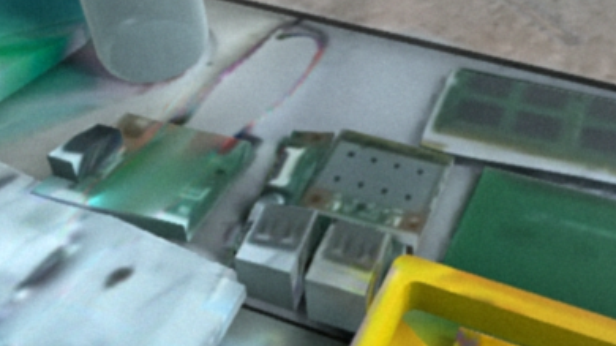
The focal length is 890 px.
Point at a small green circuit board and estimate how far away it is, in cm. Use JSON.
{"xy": [147, 196], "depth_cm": 20.7}
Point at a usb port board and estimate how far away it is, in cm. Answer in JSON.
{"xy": [332, 266], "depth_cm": 18.1}
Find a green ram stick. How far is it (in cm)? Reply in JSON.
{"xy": [548, 146], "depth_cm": 22.1}
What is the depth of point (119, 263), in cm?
19.5
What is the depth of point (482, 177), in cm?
21.4
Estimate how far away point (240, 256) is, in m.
0.18
